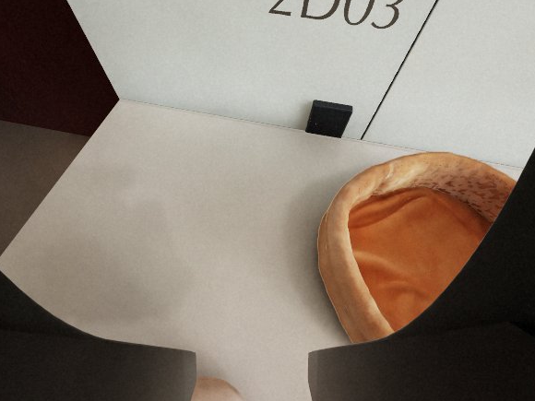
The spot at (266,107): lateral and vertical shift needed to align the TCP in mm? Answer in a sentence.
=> For the TCP to aim directly at the spot at (266,107), the required in-plane correction is 10 millimetres right and 146 millimetres up.
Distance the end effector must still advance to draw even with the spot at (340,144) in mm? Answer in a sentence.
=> Moving straight along its axis, the tool tip reaches the level of the spot at (340,144) after 271 millimetres.
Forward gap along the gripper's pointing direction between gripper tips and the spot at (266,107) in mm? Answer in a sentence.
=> In the gripper's forward direction, the gap from the tips to the spot at (266,107) measures 277 millimetres.
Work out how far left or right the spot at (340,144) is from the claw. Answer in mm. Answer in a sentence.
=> I need to move sideways to line up with the spot at (340,144), and the move is 116 millimetres right.
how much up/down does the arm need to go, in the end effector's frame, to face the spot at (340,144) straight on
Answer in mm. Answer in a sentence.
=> Relative to where the jaws point in the wrist view, the spot at (340,144) is 95 millimetres up.
